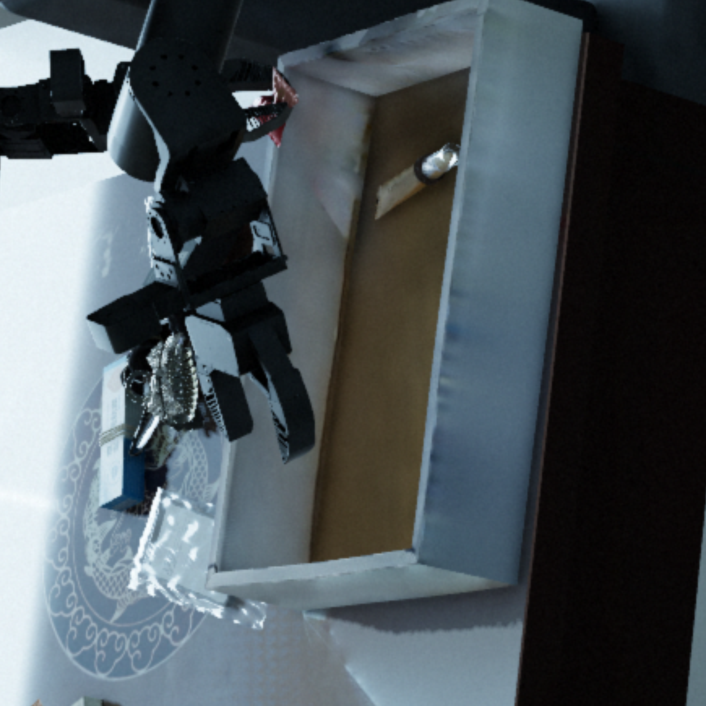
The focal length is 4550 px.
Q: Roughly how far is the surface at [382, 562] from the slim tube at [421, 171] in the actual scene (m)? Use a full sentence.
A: Going straight from the surface at [382, 562] to the slim tube at [421, 171] covers 0.41 m.
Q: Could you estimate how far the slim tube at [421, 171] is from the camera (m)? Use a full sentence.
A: The range from the camera to the slim tube at [421, 171] is 4.08 m.
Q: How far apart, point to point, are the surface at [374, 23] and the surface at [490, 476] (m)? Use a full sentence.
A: Measured point to point, the surface at [374, 23] and the surface at [490, 476] are 0.59 m apart.
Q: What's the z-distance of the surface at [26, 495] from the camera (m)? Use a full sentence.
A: The surface at [26, 495] appears at a camera distance of 4.61 m.
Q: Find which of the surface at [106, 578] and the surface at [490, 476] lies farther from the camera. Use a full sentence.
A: Between the surface at [490, 476] and the surface at [106, 578], the one that lies farther from the camera is the surface at [106, 578].
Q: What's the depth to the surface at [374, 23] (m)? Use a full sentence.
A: The camera sees the surface at [374, 23] at a depth of 4.27 m.
